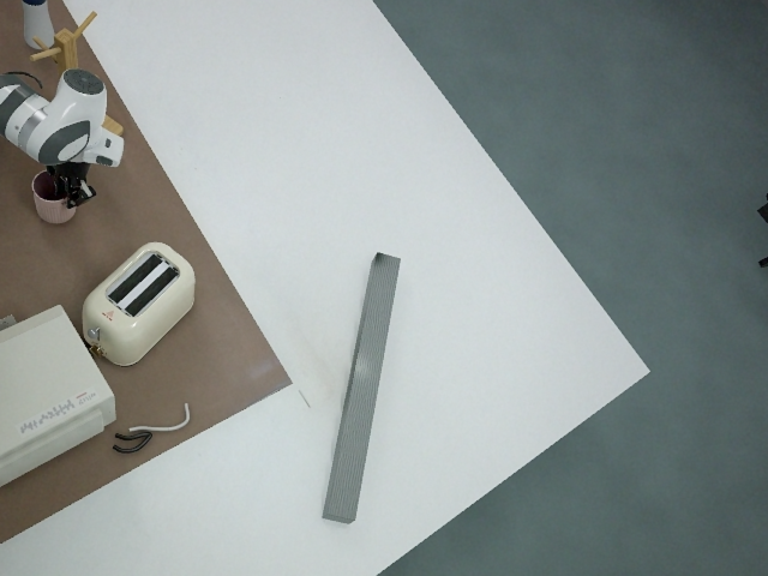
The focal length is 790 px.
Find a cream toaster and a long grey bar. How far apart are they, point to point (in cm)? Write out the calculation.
Cream toaster: pixel (161, 282), depth ≈ 163.0 cm
Long grey bar: pixel (346, 509), depth ≈ 159.7 cm
Difference across the image ≈ 59.9 cm
Depth difference = 163.0 − 159.7 = 3.3 cm
Total distance = √(difference across the image² + depth difference²) = √(59.9² + 3.3²) = 60.0 cm
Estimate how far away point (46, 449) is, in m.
1.408
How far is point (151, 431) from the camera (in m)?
1.603
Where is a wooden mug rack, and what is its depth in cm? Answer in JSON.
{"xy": [65, 57], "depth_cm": 157.5}
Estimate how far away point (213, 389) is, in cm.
167.3
